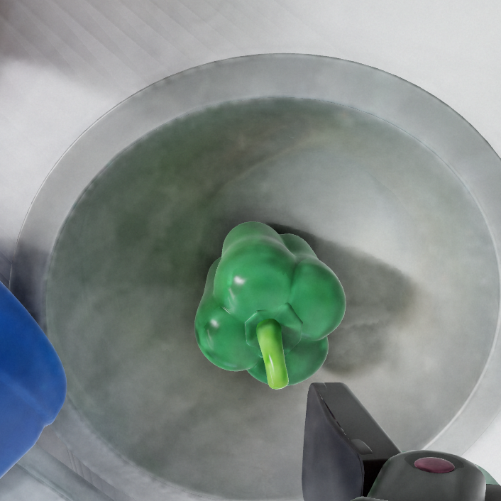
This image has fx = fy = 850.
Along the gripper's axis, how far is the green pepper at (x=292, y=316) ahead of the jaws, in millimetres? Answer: about 117 millimetres
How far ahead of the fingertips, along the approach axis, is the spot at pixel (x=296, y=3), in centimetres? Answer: about 9.9 centimetres
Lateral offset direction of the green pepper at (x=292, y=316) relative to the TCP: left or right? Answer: right
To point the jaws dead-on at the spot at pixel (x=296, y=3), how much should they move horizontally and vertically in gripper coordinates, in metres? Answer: 0.044 metres right and 0.083 metres up
